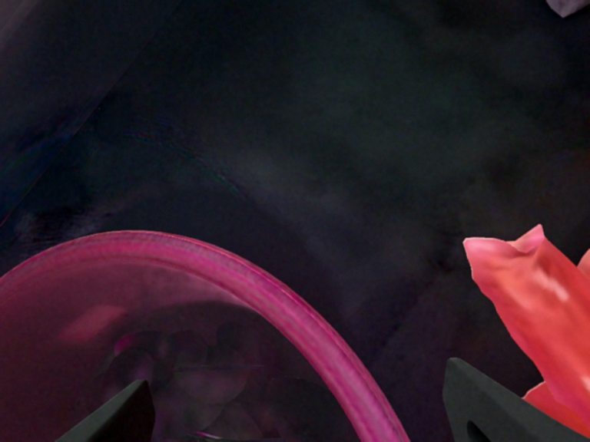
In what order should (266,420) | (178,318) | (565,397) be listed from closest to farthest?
(565,397) < (266,420) < (178,318)

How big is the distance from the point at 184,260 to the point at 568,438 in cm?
17.1

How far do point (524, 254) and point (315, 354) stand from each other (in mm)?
96

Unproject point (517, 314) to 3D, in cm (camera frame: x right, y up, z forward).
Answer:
(7.6, -3.2, 13.4)

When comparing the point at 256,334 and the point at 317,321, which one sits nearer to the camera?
the point at 317,321

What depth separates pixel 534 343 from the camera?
130 mm

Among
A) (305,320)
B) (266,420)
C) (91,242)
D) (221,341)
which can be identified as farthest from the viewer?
(221,341)

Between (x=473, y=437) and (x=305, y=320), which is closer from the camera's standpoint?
(x=473, y=437)

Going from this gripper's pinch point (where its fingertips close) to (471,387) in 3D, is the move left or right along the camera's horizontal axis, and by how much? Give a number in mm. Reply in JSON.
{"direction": "right", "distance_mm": 39}

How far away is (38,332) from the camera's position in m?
0.274

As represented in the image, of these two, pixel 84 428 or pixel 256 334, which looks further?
pixel 256 334

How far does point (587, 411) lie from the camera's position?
11.5 cm

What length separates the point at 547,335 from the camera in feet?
0.415

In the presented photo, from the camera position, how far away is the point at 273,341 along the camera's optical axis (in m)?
0.291

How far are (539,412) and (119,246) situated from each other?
0.666ft

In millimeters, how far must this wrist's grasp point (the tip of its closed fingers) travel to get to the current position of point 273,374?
178

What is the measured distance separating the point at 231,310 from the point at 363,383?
15.7 centimetres

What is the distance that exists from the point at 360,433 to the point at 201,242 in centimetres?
11.7

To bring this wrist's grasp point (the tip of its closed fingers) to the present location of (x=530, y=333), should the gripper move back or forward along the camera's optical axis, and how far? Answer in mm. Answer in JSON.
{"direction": "forward", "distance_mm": 25}

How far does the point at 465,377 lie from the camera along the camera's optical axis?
9.1cm

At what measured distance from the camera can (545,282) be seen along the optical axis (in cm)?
12.7

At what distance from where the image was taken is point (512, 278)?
0.125m

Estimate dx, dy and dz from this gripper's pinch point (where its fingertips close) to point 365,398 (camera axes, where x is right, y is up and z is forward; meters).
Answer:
(0.029, -0.030, 0.058)

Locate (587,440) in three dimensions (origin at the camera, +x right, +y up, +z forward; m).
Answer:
(0.048, -0.036, 0.064)

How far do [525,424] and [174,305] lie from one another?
0.907 feet

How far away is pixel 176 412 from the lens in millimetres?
285

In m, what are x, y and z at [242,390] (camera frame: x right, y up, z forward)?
(-0.036, -0.117, 0.270)
